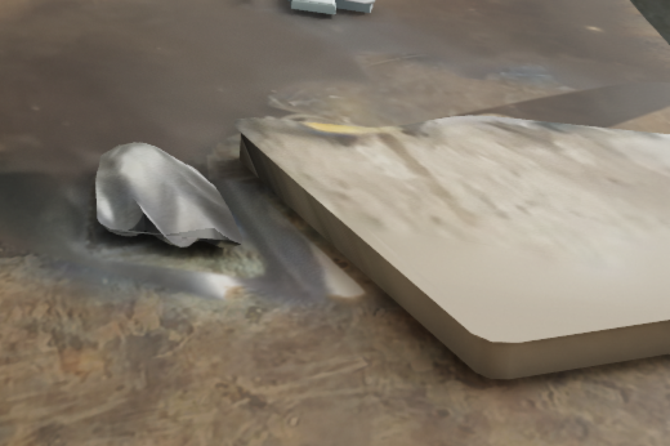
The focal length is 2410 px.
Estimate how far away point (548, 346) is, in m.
0.985
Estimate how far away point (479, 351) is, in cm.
98.2
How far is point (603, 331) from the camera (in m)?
0.994
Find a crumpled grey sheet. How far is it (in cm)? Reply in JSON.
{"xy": [147, 197], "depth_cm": 111.2}
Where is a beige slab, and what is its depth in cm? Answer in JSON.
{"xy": [468, 209], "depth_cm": 110.5}
